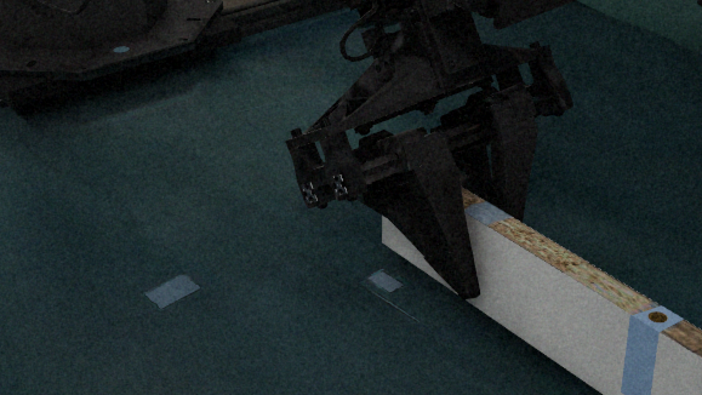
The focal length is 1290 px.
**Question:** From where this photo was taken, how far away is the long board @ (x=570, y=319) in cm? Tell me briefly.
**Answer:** The scene depth at the long board @ (x=570, y=319) is 61.4 centimeters.

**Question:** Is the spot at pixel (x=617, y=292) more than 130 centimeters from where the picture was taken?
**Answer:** no

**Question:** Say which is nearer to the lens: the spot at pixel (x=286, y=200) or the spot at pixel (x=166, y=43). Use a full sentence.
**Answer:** In the comparison between the spot at pixel (x=286, y=200) and the spot at pixel (x=166, y=43), the closer to the camera is the spot at pixel (x=286, y=200).

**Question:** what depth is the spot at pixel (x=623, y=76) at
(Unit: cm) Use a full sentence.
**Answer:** Measured from the camera, the spot at pixel (x=623, y=76) is 93.9 centimeters away.

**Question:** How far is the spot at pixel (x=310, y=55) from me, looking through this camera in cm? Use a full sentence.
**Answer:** The camera is separated from the spot at pixel (x=310, y=55) by 98.9 centimeters.

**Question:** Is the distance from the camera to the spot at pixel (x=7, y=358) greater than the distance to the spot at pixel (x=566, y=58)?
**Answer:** no

